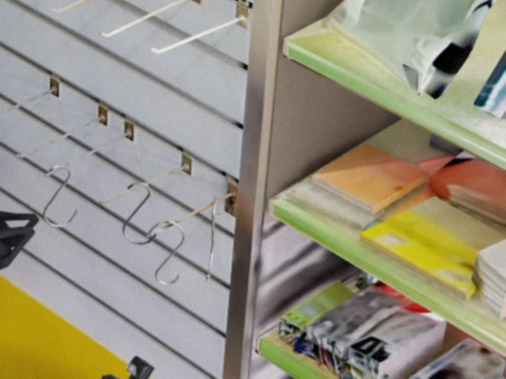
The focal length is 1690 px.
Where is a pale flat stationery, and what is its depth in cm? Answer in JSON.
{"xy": [301, 192], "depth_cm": 255.2}
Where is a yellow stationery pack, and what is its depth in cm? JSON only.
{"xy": [444, 245], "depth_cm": 244.3}
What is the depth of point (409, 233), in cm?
246.3
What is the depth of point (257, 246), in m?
2.607
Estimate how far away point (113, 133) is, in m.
2.741
